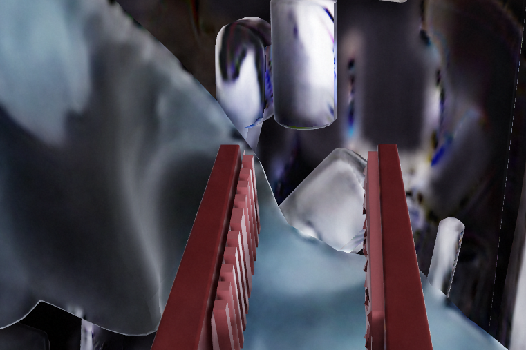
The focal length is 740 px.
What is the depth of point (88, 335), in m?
0.290
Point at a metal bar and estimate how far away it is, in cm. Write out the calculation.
Pixel: (444, 234)
Endpoints: (437, 289), (453, 217)
Span in the image = √((453 - 437)² + (289 - 217)²) = 74 px
Physical span ≈ 2.0 cm
Distance from the camera = focal length × physical span / span in the image = 740 × 2.0 / 74 = 20.0 cm
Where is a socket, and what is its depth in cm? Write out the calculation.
Pixel: (310, 71)
Endpoints: (272, 61), (337, 61)
Span in the image = 337 - 272 = 65 px
Physical span ≈ 1.7 cm
Distance from the camera = focal length × physical span / span in the image = 740 × 1.7 / 65 = 19.4 cm
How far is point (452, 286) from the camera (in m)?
0.226
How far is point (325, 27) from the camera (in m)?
0.193
